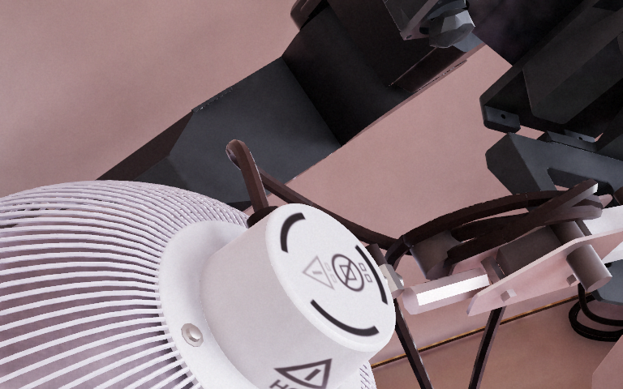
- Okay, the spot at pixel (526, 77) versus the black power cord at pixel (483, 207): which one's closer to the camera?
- the black power cord at pixel (483, 207)
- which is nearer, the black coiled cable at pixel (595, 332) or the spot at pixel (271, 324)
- the spot at pixel (271, 324)
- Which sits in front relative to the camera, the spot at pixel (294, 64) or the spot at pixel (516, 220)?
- the spot at pixel (516, 220)
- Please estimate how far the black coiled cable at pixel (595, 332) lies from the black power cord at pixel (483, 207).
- 48.4 inches
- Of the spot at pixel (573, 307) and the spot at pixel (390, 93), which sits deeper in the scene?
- the spot at pixel (573, 307)
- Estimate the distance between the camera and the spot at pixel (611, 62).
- 14.2 inches
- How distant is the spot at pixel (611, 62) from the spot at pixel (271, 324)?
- 6.9 inches
